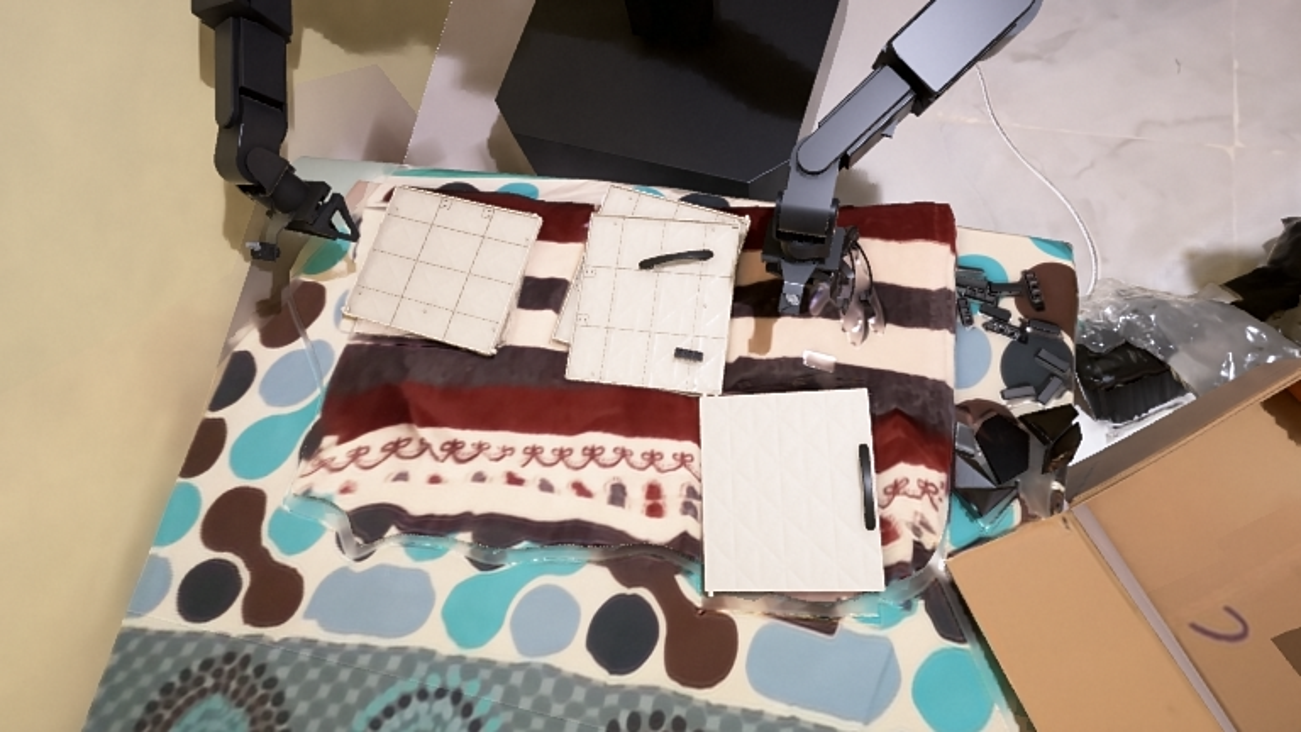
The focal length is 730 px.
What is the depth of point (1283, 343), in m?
1.228
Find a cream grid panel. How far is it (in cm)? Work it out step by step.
Pixel: (627, 339)
Endpoints: (643, 387), (662, 217)
Apparent span = sqrt((662 - 643)^2 + (387 - 217)^2) = 171 px
True span ≈ 28.2 cm
Depth = focal length * true span / apparent span = 730 * 28.2 / 171 = 120.4 cm
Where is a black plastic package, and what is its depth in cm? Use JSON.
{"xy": [1144, 385], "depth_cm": 129.8}
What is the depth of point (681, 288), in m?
1.147
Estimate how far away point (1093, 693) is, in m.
0.885
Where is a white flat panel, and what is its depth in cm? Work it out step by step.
Pixel: (761, 509)
Endpoints: (788, 393), (794, 591)
Apparent span = sqrt((794 - 788)^2 + (591 - 393)^2) = 198 px
True span ≈ 27.7 cm
Depth = focal length * true span / apparent span = 730 * 27.7 / 198 = 102.1 cm
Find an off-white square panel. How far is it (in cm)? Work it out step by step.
Pixel: (453, 244)
Endpoints: (422, 335), (460, 198)
Apparent span = sqrt((460 - 422)^2 + (335 - 198)^2) = 142 px
True span ≈ 24.7 cm
Depth = focal length * true span / apparent span = 730 * 24.7 / 142 = 127.0 cm
